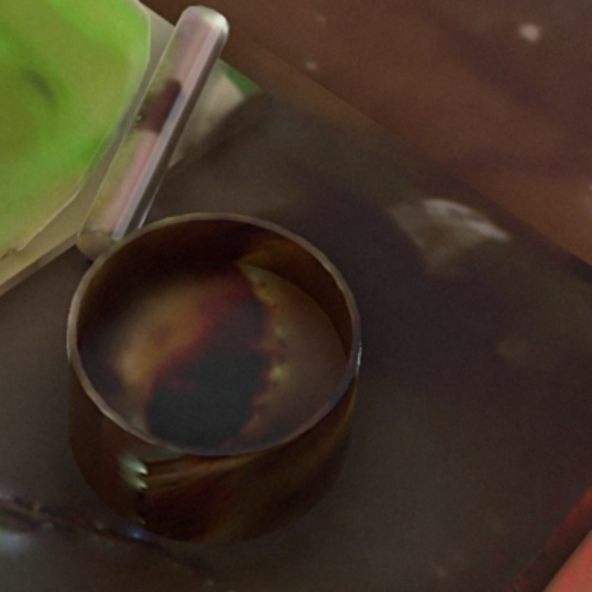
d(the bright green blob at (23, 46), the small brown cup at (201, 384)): 3 inches.
